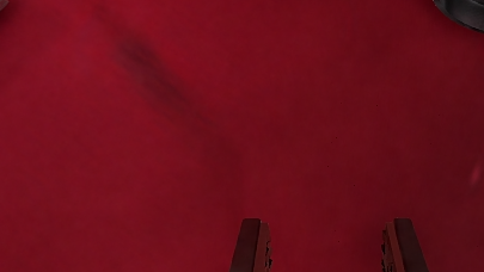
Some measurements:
Along the tool's pointing axis, how far past the tip is the spot at pixel (310, 111)?
approximately 6.8 centimeters

For the fingers to point straight at the spot at pixel (443, 261), how much horizontal and vertical travel is needed?
4.9 centimeters to the right, 4.2 centimeters down

How far should the fingers shift up or down, in the wrist frame, to be in line with the spot at pixel (310, 111)?
1.2 centimeters up

